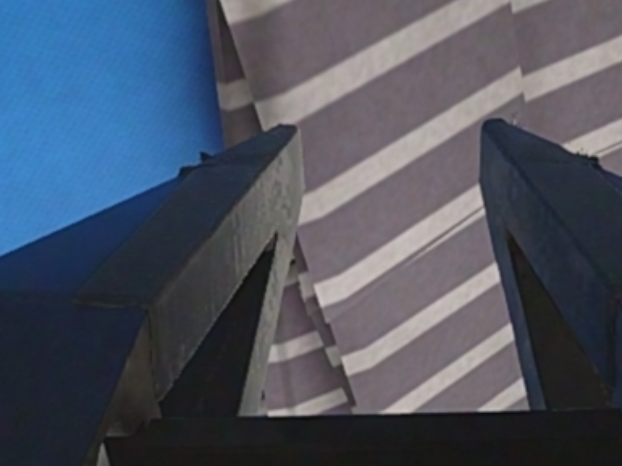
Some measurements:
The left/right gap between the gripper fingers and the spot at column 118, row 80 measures six centimetres to the left.
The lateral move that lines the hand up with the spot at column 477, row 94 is two centimetres to the right.
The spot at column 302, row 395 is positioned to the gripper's left.
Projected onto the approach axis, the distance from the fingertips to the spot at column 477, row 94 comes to six centimetres.
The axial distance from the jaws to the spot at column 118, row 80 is four centimetres.
